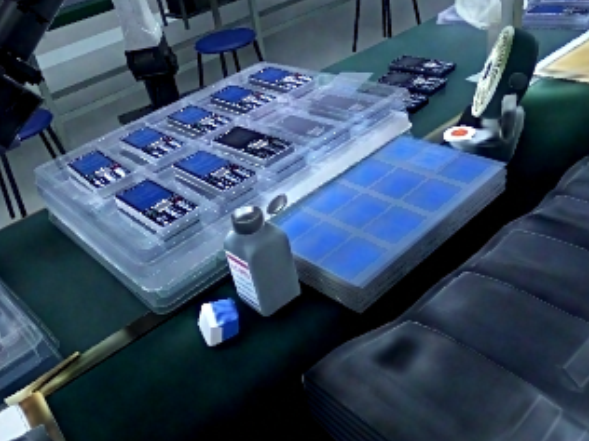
> What's the depth to the flat cardboard sheet near (586,64), in m?
Close to 0.951 m.
> Which is at a greater distance from the camera, the clear tray near (304,118) or the spot at pixel (155,343)?
It's the clear tray near (304,118).
> Could you check which is nearer to the camera, the spot at pixel (211,253) or the desk fan near (491,106)?
The spot at pixel (211,253) is in front.
> Is the spot at pixel (127,419) nearer to the point the photo was taken from than the spot at pixel (474,436)?
No
> Estimate the camera's range to the spot at pixel (410,384). In m, please.
Somewhere near 0.410 m.
> So which is further, the spot at pixel (241,307) or the spot at pixel (502,406)?
The farther one is the spot at pixel (241,307).
> how far the desk fan near (491,106) from the flat cardboard sheet near (586,64)
In m, please.
0.364 m or so.
